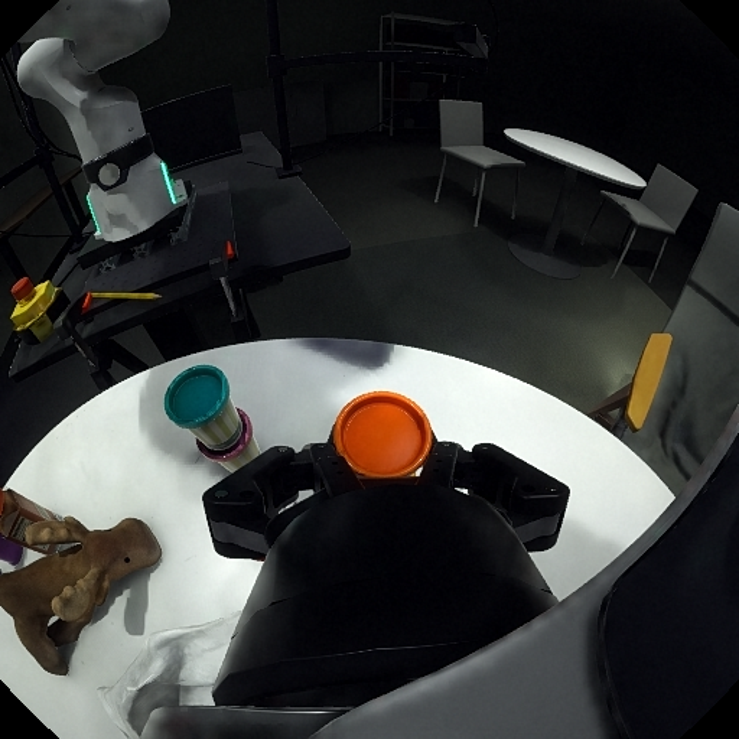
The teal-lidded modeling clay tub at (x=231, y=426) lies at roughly 23.0 centimetres from the camera.
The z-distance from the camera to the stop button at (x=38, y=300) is 31.5 centimetres.
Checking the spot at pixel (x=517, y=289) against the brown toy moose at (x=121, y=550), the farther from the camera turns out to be the spot at pixel (x=517, y=289).
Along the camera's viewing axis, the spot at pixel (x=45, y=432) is 104.5 centimetres out.
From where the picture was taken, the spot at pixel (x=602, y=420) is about 89.1 centimetres away.
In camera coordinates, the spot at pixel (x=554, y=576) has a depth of 21.9 centimetres.
